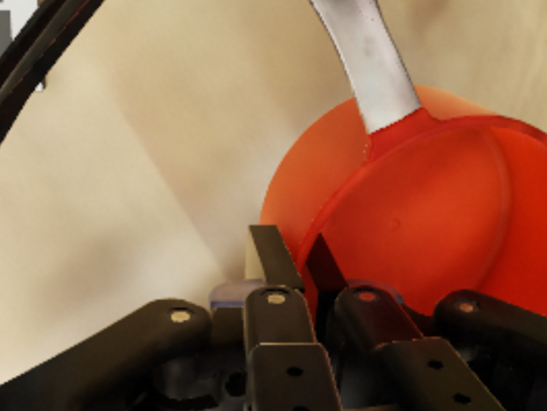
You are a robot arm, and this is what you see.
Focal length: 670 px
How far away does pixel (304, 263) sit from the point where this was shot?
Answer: 151 mm
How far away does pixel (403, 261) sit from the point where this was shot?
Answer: 210 mm
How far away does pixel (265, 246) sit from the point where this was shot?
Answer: 156 mm
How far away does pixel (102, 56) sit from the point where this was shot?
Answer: 236 mm
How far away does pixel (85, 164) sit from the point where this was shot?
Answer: 250 mm
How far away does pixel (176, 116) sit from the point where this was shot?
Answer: 249 mm
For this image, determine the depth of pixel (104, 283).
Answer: 270 mm
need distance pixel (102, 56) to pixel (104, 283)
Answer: 94 mm
